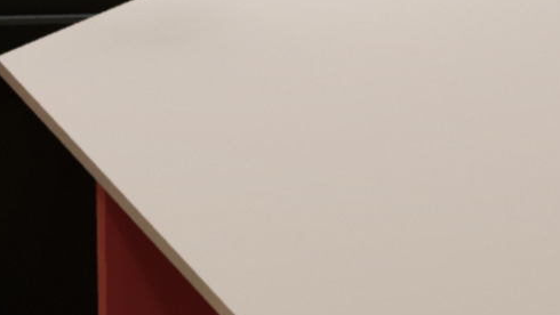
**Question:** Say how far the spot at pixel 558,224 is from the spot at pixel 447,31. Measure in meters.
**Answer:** 0.40 m

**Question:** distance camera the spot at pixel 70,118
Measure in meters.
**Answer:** 2.57 m

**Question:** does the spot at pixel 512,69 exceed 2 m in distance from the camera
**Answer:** yes

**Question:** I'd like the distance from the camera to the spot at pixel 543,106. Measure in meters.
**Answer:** 2.45 m

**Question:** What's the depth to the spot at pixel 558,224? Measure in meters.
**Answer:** 2.25 m

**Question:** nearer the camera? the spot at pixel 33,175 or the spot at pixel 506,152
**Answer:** the spot at pixel 506,152

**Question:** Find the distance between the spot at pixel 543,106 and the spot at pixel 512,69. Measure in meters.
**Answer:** 0.08 m

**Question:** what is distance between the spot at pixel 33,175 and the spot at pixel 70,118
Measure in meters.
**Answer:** 0.38 m

